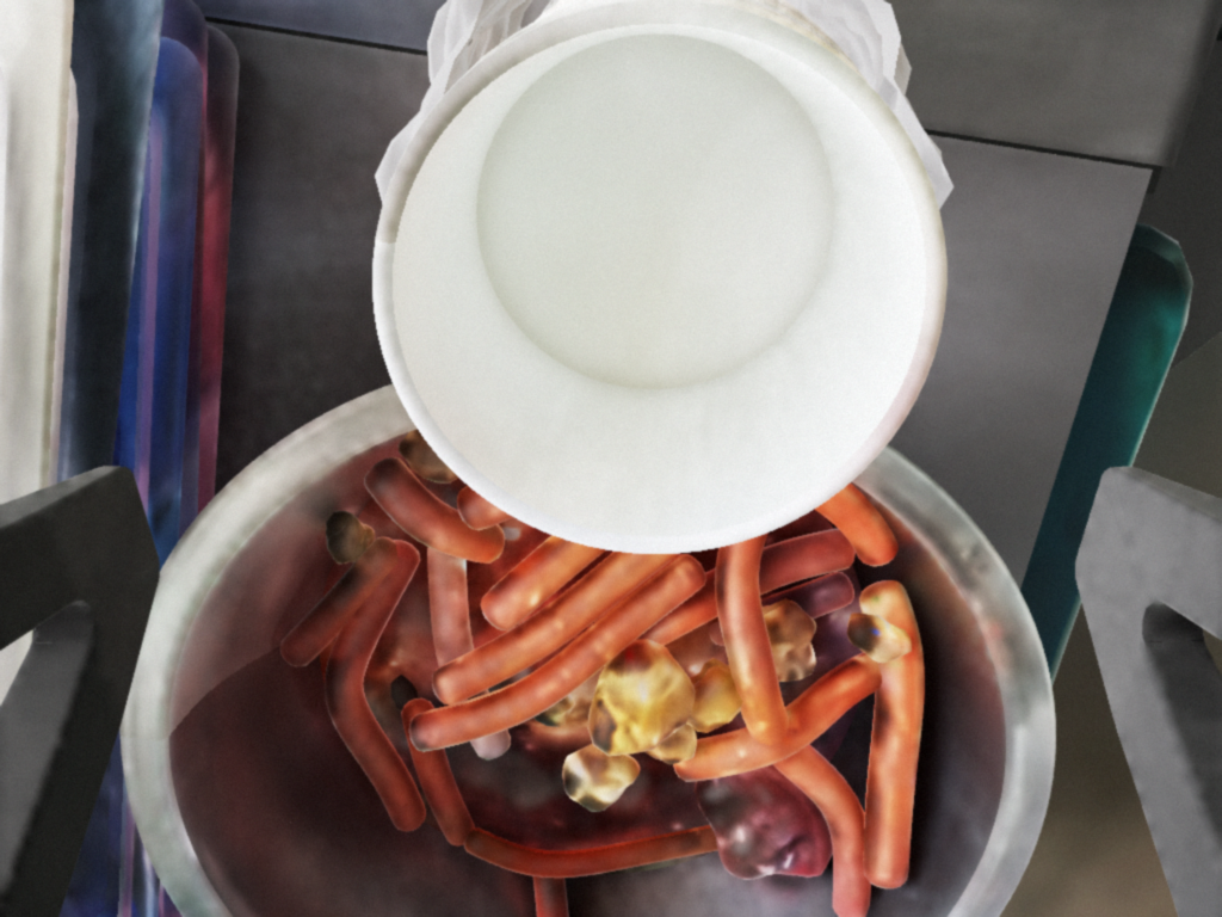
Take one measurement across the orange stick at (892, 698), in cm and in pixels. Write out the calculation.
True span ≈ 13.9 cm
Edges: (891, 580), (895, 888)
Span in pixels = √((895 − 891)² + (888 − 580)²) = 308 px
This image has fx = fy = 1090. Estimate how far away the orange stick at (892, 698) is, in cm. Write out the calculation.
Depth = focal length × true span ÷ span in pixels = 1090 × 13.9 ÷ 308 = 49.2 cm
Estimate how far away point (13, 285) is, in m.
0.294
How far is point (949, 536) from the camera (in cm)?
39.0
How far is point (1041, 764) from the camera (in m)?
0.429
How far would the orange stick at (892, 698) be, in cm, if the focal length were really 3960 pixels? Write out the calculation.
Depth = focal length × true span ÷ span in pixels = 3960 × 13.9 ÷ 308 = 178.7 cm
